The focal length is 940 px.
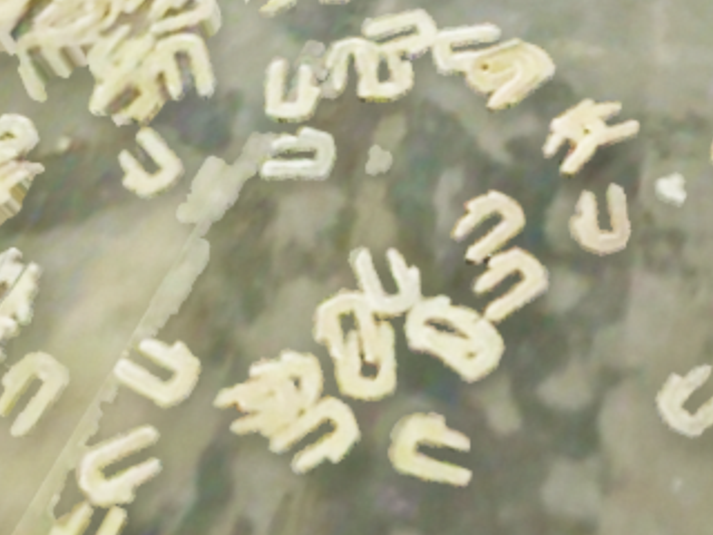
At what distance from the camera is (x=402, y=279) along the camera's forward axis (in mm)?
158

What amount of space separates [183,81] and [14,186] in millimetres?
35

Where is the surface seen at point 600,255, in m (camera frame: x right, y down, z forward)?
(0.041, -0.002, 0.156)

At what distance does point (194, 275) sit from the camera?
16.4 centimetres

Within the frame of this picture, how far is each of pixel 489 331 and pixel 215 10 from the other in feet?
0.271

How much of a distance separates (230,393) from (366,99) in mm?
60

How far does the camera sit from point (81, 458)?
152 mm

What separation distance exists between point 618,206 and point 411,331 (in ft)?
0.137

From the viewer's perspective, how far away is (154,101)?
180 millimetres

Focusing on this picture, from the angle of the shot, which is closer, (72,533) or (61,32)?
(72,533)

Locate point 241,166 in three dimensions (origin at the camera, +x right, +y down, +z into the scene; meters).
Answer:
(-0.020, -0.018, 0.172)

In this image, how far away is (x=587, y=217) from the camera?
0.158m

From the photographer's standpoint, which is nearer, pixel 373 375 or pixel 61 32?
pixel 373 375

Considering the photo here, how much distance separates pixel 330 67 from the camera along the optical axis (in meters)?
0.179

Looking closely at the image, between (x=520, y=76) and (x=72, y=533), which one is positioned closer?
(x=72, y=533)

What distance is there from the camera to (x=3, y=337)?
163mm

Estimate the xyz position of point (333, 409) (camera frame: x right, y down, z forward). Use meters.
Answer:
(-0.003, 0.022, 0.150)

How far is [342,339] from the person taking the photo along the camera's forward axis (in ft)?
0.507

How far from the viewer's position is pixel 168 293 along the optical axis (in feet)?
0.534

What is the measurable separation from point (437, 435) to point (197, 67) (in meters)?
0.084

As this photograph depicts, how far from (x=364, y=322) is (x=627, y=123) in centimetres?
5.9
